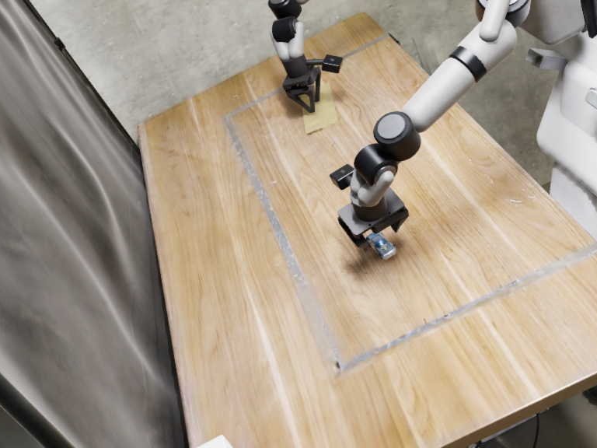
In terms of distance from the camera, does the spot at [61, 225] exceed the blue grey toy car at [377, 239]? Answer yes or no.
No

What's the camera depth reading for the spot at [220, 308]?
1.56 meters

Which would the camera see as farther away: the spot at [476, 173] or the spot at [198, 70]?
The spot at [198, 70]

